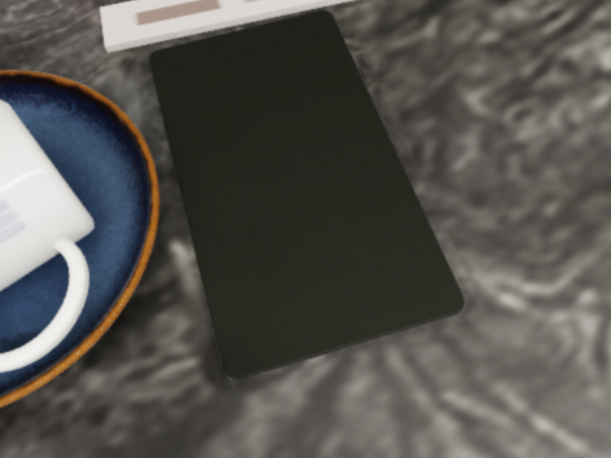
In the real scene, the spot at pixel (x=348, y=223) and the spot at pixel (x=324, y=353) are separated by 7.8 centimeters, point to point.
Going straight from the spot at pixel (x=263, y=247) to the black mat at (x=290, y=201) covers 3.4 centimeters.
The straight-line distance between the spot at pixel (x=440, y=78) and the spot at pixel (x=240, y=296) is 20.2 centimeters.
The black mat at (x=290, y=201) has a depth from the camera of 33.7 centimeters.
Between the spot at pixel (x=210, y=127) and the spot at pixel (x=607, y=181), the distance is 24.7 centimeters.
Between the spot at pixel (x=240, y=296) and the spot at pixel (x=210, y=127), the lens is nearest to the spot at pixel (x=240, y=296).
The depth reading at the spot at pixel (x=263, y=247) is 32.3 centimeters.
